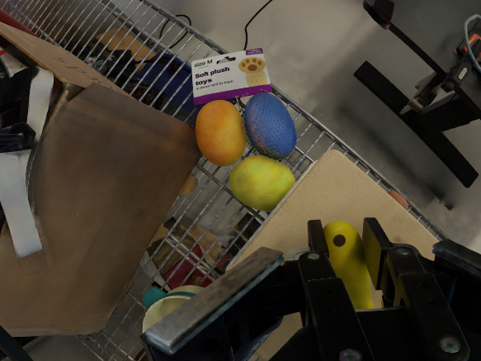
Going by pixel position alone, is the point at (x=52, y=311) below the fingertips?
yes
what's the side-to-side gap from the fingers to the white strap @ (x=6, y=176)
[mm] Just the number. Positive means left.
264
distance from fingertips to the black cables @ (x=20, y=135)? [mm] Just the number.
258
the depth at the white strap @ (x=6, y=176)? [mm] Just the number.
207
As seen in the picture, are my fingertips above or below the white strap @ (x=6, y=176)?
below
